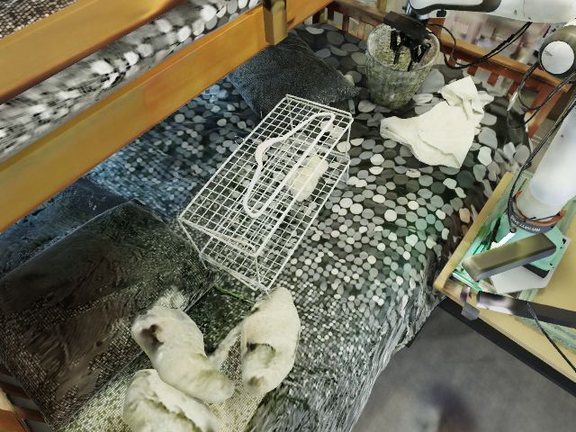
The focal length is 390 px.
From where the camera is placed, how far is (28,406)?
151.2 centimetres

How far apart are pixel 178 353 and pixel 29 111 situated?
0.647 meters

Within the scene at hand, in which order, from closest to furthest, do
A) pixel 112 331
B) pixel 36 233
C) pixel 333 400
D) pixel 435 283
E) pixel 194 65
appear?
pixel 194 65, pixel 112 331, pixel 333 400, pixel 435 283, pixel 36 233

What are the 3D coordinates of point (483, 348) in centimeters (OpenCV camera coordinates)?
(95.0, 64.4, 187.2)

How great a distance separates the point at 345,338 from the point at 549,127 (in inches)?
95.72

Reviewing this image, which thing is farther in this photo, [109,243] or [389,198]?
[389,198]

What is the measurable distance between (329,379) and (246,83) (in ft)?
4.053

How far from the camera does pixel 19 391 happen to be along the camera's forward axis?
1136 mm

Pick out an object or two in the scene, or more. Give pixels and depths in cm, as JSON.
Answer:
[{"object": "white clothes hanger", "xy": [259, 153], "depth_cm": 111.3}, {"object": "cream cloth", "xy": [446, 127], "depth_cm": 159.0}, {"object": "dark pillow", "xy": [104, 290], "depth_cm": 110.8}, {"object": "white wire rack", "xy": [256, 283], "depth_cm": 107.6}]

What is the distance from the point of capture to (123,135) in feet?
2.410

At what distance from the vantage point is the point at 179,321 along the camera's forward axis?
109.9 centimetres

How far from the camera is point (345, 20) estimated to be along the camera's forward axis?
2017 mm

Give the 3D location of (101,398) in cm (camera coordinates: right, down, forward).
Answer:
(-51.9, 50.7, 107.2)

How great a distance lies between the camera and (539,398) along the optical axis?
1745 mm

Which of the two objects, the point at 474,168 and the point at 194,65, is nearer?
the point at 194,65

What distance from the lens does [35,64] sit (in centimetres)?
55.0

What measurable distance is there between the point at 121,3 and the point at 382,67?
111.6 centimetres

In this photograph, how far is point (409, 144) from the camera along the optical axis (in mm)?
1524
